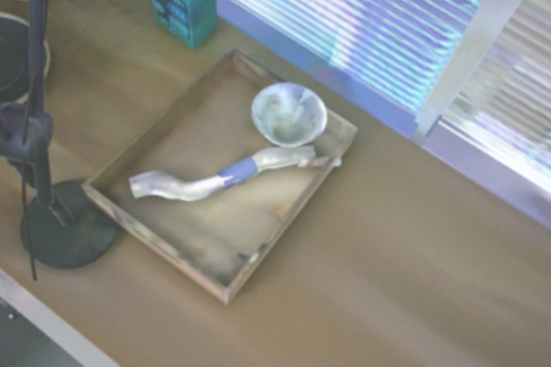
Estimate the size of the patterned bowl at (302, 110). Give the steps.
Real size ~ 13.5 cm
Edge pixels: (252, 114), (326, 114)
Apparent size = 326 - 252 = 74 px
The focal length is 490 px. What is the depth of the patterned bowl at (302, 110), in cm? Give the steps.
Distance = focal length * real size / apparent size = 490 * 13.5 / 74 = 89.4 cm
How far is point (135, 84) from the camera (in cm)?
96.1
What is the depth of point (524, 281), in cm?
88.7
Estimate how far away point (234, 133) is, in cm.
92.7
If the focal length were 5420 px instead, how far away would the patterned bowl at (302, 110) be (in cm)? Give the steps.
Distance = focal length * real size / apparent size = 5420 * 13.5 / 74 = 988.8 cm
